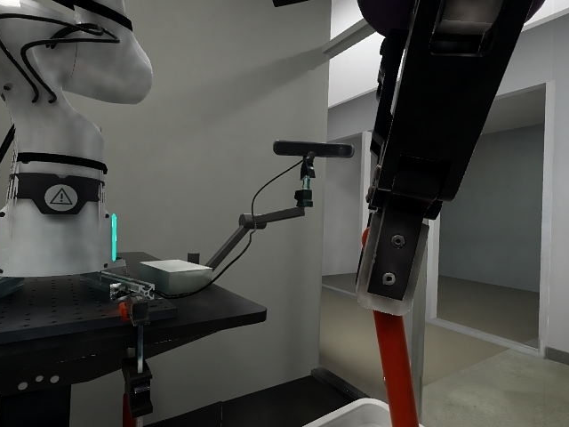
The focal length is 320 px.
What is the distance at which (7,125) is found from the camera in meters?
1.33

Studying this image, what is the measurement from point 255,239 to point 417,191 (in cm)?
182.3

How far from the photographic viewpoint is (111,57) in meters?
0.51

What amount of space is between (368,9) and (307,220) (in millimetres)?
1963

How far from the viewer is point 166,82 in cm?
163.9

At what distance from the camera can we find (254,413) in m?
1.70

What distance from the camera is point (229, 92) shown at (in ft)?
5.95

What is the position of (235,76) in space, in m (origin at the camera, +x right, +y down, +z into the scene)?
(-0.272, -0.772, 1.829)

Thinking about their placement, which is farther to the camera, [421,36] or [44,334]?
[44,334]

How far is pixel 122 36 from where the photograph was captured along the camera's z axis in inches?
20.23

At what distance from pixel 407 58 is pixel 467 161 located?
3.4 centimetres

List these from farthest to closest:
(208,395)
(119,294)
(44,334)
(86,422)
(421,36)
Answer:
(208,395), (86,422), (119,294), (44,334), (421,36)

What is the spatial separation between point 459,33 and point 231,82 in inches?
74.54

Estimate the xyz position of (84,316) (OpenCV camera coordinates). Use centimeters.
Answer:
(-25.3, 13.0, 42.3)

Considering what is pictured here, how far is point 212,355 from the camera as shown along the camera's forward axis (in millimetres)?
1774

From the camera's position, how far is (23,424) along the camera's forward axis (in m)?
0.40

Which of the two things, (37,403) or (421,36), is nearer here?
(421,36)
